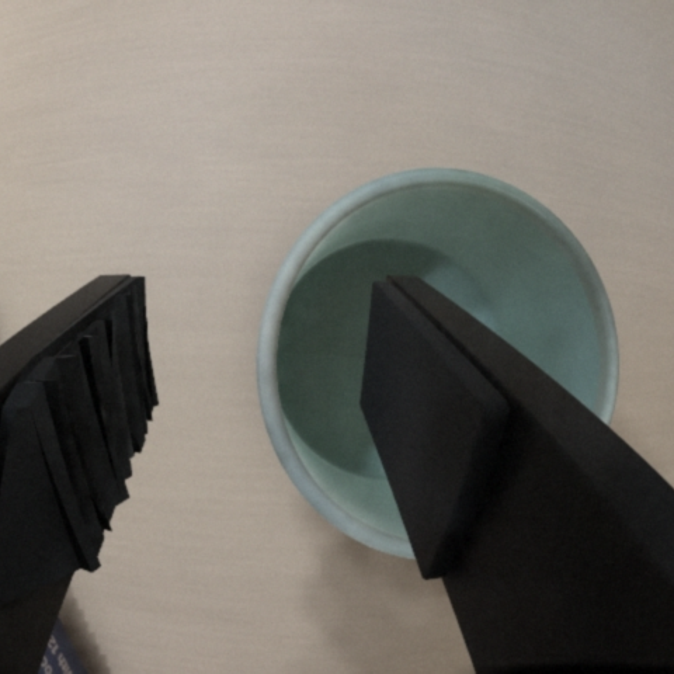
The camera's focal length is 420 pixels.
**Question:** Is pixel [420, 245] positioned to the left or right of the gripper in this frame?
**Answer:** right

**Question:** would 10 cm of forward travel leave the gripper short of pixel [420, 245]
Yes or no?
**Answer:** no

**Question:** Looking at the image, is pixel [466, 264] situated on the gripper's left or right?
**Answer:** right

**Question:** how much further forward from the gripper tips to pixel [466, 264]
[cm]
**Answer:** ~7.3 cm

